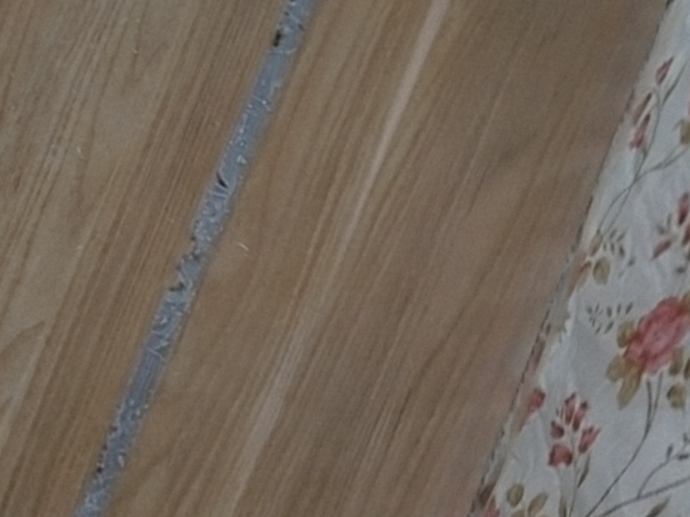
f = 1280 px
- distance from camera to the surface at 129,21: 36 inches
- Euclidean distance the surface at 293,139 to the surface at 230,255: 4 inches
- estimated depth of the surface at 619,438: 34 inches
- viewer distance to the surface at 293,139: 37 inches
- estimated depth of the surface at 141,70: 36 inches
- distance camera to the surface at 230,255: 36 inches
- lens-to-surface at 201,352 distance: 36 inches
